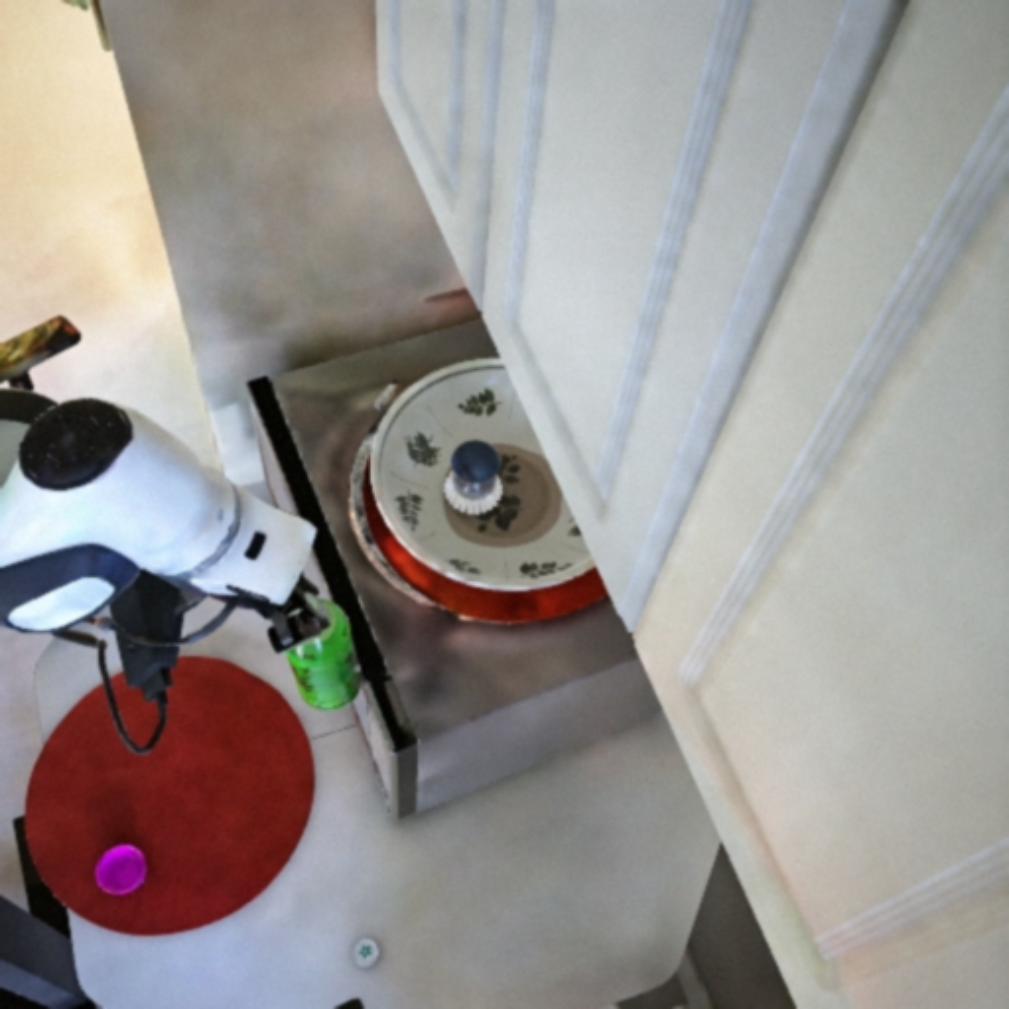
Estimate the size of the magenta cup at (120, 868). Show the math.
Actual size ≈ 5.8 cm
Edge pixels: (105, 853), (137, 885)
Size in the image = sqrt((137 - 105)^2 + (885 - 853)^2) = 45 px
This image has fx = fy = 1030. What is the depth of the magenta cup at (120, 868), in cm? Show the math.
Depth = focal length * actual size / size in the image = 1030 * 5.8 / 45 = 132.8 cm
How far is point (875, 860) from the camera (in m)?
0.510
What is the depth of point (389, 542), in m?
1.244
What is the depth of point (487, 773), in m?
1.346
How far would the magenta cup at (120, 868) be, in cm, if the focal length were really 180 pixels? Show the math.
Depth = focal length * actual size / size in the image = 180 * 5.8 / 45 = 23.2 cm
